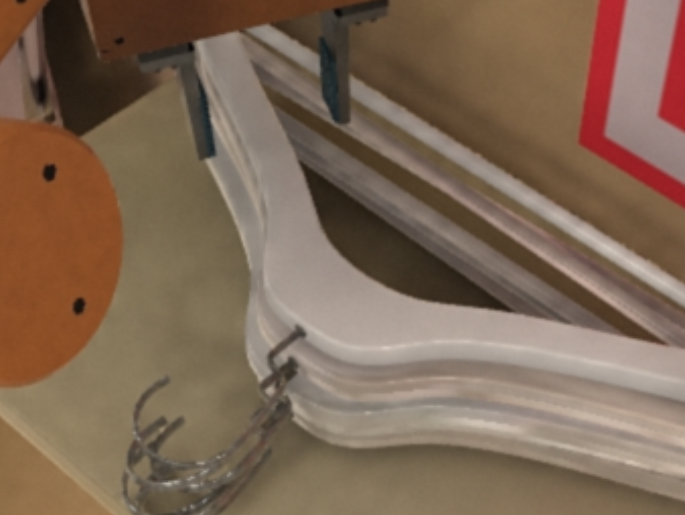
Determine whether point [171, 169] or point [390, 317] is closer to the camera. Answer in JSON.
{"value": "point [390, 317]"}
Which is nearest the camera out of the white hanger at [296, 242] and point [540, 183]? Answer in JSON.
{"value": "white hanger at [296, 242]"}
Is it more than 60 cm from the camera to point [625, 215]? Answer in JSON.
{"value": true}
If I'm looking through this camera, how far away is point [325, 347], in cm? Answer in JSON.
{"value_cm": 71.8}
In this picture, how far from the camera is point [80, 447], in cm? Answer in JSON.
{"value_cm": 79.6}
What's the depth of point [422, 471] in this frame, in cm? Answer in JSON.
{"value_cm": 77.9}
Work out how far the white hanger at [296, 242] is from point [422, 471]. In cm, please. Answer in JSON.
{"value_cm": 13.8}
